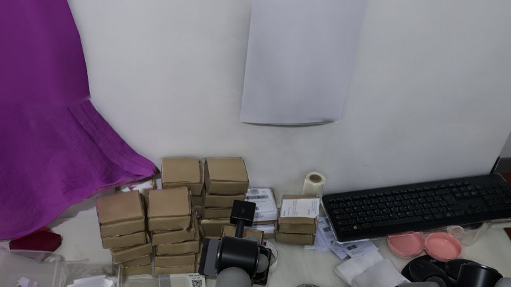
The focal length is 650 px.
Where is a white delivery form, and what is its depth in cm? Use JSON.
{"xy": [307, 208], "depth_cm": 135.7}
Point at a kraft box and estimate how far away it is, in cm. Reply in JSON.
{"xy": [160, 215], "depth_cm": 118.6}
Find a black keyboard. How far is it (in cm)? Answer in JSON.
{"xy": [440, 204], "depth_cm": 142.6}
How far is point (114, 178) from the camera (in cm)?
121.6
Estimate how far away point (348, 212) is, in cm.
141.3
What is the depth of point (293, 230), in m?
1.349
